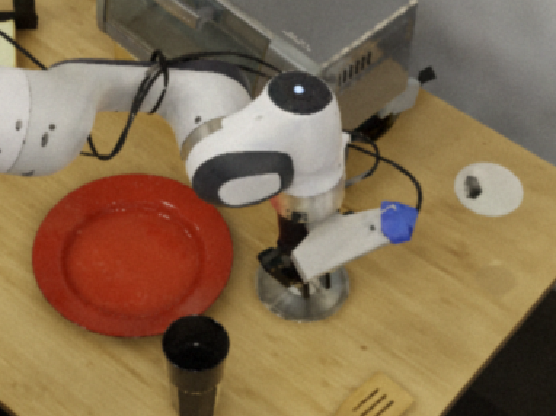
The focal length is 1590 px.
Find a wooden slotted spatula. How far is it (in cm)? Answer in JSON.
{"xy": [390, 413], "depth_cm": 188.6}
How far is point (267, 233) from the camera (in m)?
2.083
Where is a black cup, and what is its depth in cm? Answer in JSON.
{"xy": [200, 390], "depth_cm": 181.6}
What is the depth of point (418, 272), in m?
2.040
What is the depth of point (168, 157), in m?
2.173
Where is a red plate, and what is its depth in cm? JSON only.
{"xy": [149, 262], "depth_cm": 204.6}
